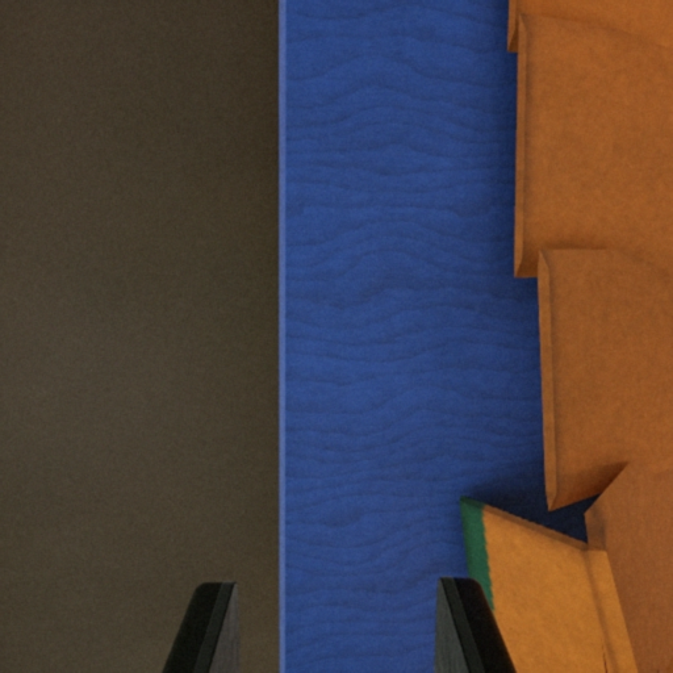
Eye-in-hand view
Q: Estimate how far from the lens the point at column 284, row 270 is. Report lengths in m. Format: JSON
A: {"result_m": 0.181}
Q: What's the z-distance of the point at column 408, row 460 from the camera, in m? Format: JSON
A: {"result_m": 0.199}
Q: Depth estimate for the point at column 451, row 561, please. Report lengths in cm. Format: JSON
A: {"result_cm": 20.9}
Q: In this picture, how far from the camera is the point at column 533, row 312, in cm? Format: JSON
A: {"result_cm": 19.8}
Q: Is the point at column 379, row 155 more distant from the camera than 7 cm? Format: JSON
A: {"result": true}
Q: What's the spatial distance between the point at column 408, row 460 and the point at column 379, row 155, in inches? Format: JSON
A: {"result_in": 4.1}
